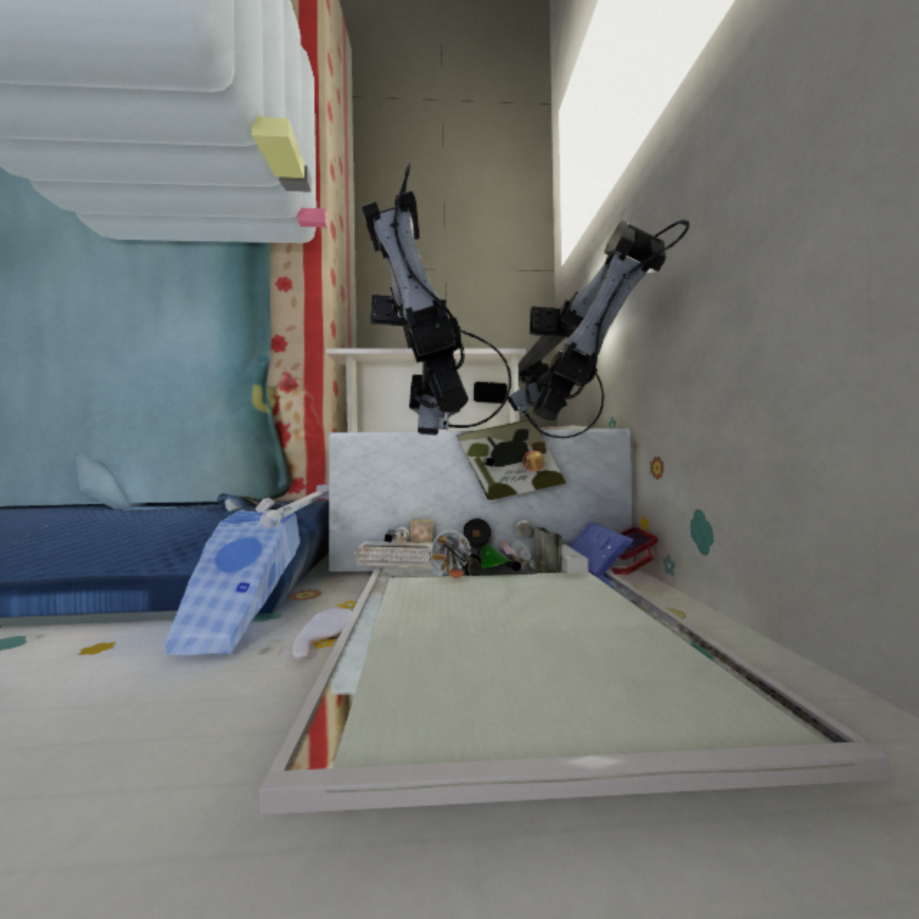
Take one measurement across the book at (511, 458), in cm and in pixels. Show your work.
Actual span ≈ 22.7 cm
Edge pixels: (472, 467), (549, 450)
Apparent span = sqrt((549 - 472)^2 + (467 - 450)^2) = 79 px
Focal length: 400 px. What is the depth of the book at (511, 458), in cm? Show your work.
Depth = focal length * actual span / apparent span = 400 * 22.7 / 79 = 114.9 cm
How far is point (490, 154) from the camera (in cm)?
188.1
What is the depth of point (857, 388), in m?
0.55
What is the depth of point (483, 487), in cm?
113.2
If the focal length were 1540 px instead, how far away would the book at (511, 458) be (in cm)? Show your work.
Depth = focal length * actual span / apparent span = 1540 * 22.7 / 79 = 442.5 cm
